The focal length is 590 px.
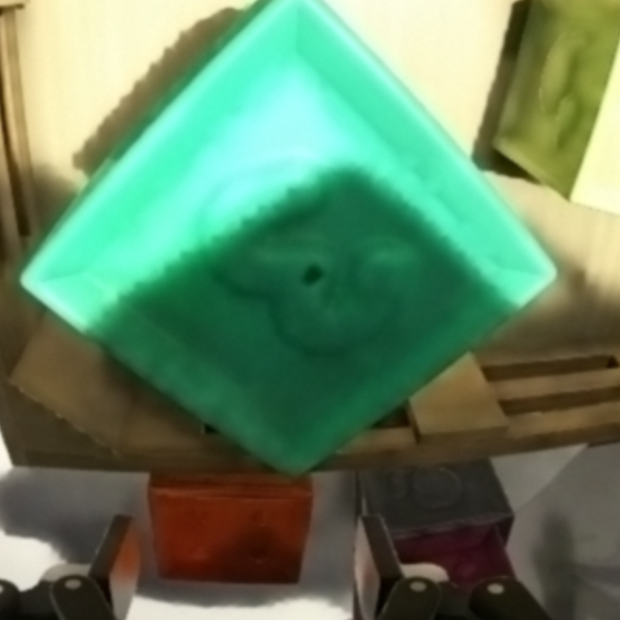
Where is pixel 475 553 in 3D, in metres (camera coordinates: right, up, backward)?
(0.060, -0.089, -0.197)

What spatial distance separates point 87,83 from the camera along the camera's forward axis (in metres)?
0.16

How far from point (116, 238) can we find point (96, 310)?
0.01 meters

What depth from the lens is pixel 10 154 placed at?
156 millimetres

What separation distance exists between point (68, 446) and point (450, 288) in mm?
132

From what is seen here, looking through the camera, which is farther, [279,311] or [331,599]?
[331,599]

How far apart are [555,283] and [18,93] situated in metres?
0.20

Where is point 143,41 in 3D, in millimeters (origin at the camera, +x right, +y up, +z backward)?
(-48, 77, -152)

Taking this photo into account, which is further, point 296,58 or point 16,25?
point 16,25

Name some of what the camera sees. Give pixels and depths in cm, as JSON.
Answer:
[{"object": "lime green block", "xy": [574, 89], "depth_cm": 14.0}]

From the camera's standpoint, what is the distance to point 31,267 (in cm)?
7.2

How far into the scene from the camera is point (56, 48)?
0.492ft

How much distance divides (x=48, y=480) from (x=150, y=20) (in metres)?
0.20

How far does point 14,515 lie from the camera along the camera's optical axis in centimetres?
26.1

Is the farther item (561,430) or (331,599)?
(331,599)

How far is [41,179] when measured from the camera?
0.17m

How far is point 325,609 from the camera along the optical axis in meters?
0.32

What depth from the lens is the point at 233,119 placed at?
0.07 metres
